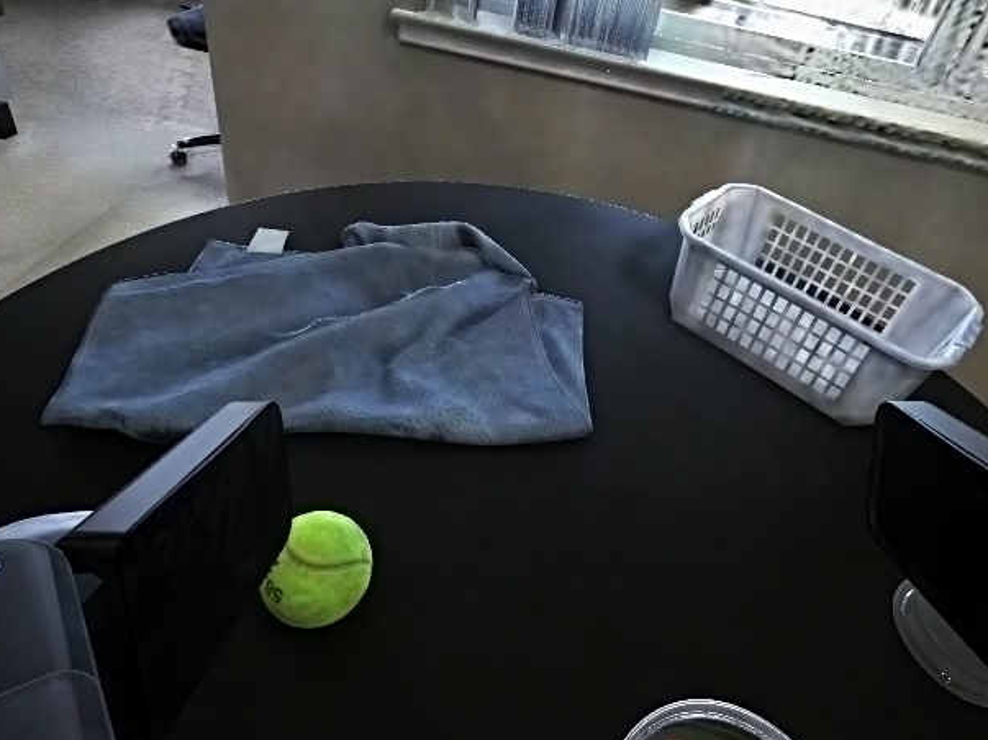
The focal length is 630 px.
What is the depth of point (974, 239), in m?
1.191
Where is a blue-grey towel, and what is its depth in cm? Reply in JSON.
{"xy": [485, 352], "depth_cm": 59.6}
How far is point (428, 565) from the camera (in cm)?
44.1
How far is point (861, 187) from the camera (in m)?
1.154
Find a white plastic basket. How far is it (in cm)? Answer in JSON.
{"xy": [857, 377], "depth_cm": 60.0}
